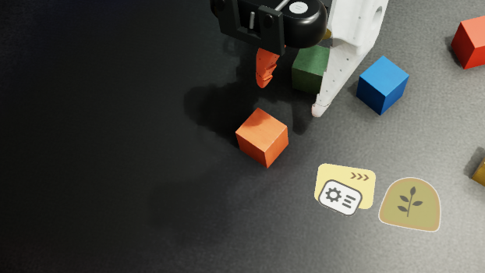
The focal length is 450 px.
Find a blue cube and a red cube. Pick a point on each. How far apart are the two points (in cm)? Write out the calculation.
Blue cube: at (379, 92), depth ≈ 36.5 cm
Red cube: at (483, 40), depth ≈ 38.0 cm
Difference in the image plane ≈ 10.2 cm
Depth difference = 38.0 - 36.5 = 1.5 cm
Straight-line distance = √(difference in the image plane² + depth difference²) = √(10.2² + 1.5²) = 10.3 cm
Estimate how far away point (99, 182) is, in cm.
37.4
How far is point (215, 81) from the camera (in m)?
0.409
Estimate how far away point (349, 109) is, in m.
0.393
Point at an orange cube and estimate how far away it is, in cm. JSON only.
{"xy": [256, 138], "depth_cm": 35.1}
